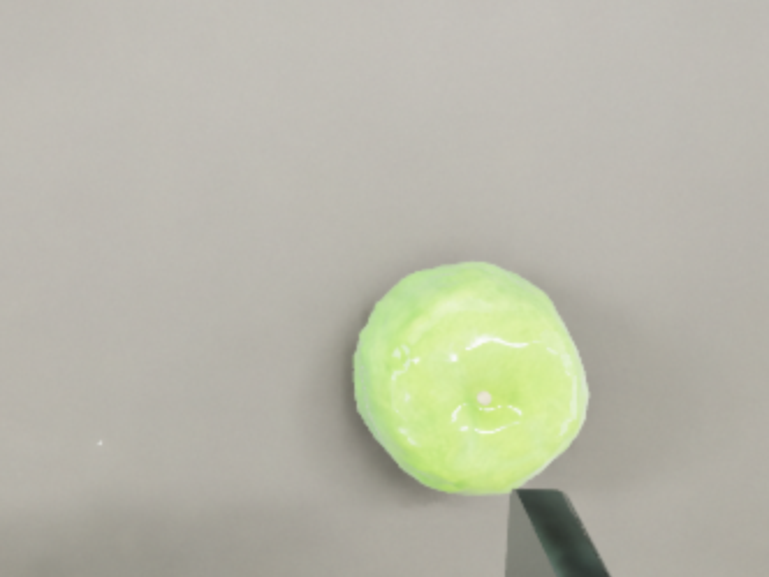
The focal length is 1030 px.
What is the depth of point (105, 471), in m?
0.387
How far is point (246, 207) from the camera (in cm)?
38.1
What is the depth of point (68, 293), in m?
0.385
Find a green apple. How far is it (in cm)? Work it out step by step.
Position in the image: (448, 367)
Edges: (391, 289), (548, 465)
Size in pixels = sqrt((548 - 391)^2 + (465 - 289)^2) = 236 px
Physical size ≈ 7.5 cm
Depth = focal length * physical size / size in pixels = 1030 * 7.5 / 236 = 32.7 cm
